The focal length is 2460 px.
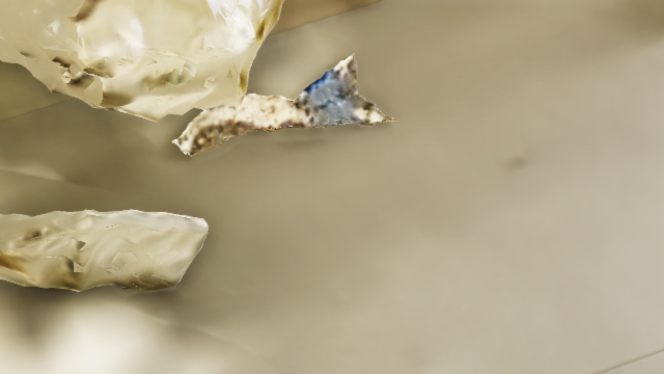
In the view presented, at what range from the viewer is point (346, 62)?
1.192 m

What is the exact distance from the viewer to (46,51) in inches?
44.69

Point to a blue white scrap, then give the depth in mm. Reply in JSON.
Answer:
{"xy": [211, 129], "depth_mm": 1177}

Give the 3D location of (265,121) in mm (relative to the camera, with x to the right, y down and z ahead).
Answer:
(-32, -32, 1180)

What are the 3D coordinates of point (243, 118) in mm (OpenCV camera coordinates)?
(-43, -33, 1179)

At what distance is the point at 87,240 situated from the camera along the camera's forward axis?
3.659 ft

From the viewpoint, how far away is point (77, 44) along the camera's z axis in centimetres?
112.7

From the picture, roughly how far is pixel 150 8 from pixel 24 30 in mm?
61

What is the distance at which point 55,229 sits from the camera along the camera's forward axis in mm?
1112

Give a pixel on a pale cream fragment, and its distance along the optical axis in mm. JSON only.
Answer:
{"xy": [68, 252], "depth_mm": 1122}

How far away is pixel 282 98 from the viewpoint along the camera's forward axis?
118.4 centimetres

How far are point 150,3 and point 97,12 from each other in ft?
0.087

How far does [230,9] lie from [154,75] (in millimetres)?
47

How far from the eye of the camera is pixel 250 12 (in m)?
1.157

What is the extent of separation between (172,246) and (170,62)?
8.5 cm

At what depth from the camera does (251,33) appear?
1.151 metres
